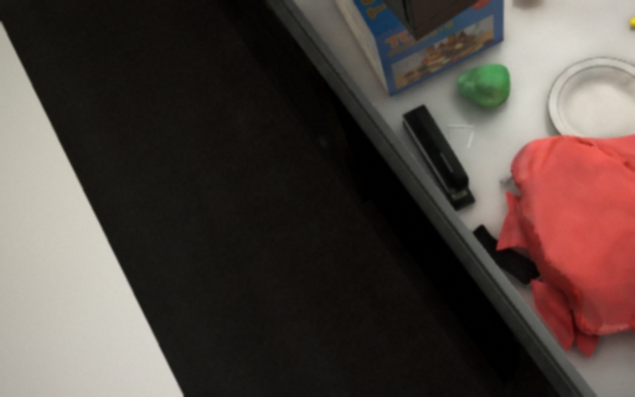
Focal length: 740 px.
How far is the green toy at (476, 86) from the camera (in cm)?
108.3
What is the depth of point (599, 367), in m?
0.951
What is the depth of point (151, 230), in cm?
217.8
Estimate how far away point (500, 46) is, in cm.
116.1
